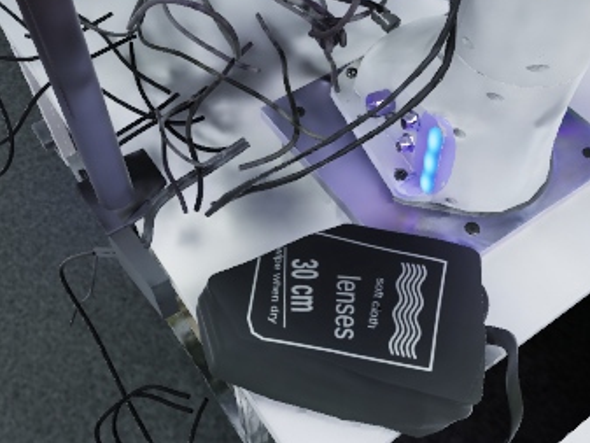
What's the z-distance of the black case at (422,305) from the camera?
roughly 476 millimeters
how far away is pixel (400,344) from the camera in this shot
roughly 459 millimeters
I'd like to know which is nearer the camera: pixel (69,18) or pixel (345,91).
pixel (69,18)
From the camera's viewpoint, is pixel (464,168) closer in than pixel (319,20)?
yes
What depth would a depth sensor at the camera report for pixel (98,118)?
roughly 490 millimeters
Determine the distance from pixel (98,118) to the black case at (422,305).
roughly 286 millimeters
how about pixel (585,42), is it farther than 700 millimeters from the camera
no
